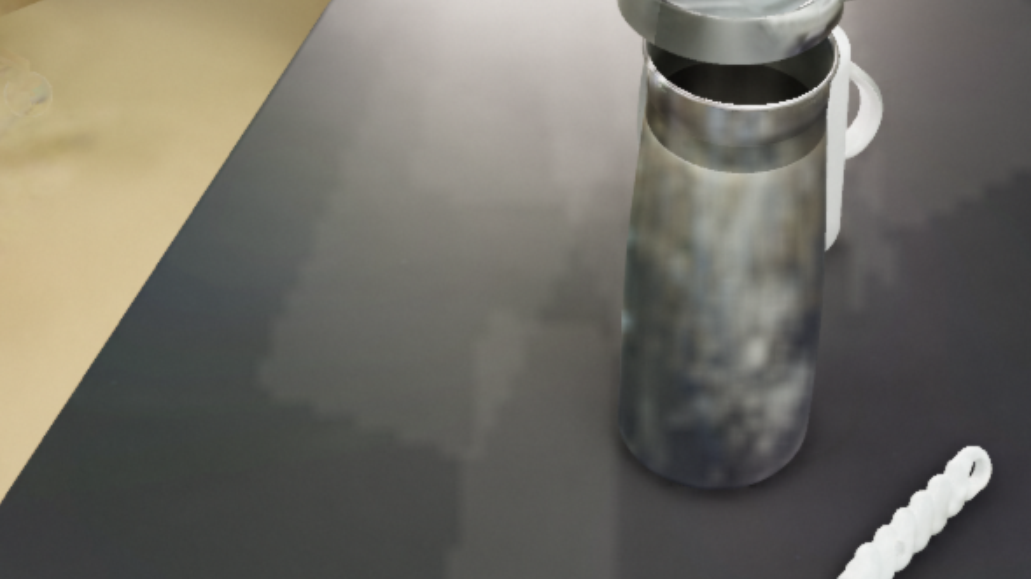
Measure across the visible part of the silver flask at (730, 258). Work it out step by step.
Real size ≈ 8.8 cm
Opposite edges: (626, 251), (824, 265)
Size in the image = √((824 − 626)² + (265 − 251)²) = 198 px
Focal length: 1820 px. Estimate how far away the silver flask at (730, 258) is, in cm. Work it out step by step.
Distance from the camera = focal length × real size ÷ size in the image = 1820 × 8.8 ÷ 198 = 80.9 cm
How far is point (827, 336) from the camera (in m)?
0.951
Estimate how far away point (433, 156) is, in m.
1.056
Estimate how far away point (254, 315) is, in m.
0.950
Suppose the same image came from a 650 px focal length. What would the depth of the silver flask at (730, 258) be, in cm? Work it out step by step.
Distance from the camera = focal length × real size ÷ size in the image = 650 × 8.8 ÷ 198 = 28.9 cm
